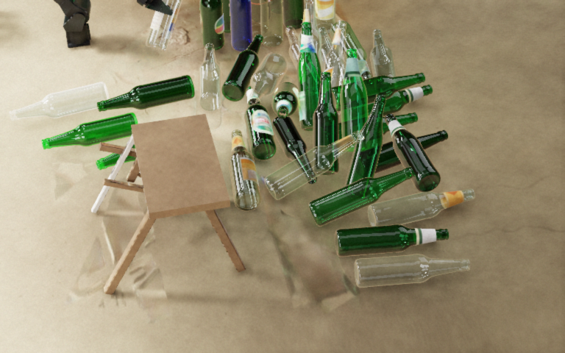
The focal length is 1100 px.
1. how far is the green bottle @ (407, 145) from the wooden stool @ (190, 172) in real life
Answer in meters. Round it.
approximately 0.6 meters
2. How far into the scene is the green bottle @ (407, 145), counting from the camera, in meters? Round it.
approximately 2.7 meters
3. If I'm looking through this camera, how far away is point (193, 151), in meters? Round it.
approximately 2.5 meters
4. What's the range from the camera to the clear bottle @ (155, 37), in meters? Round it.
approximately 3.1 meters
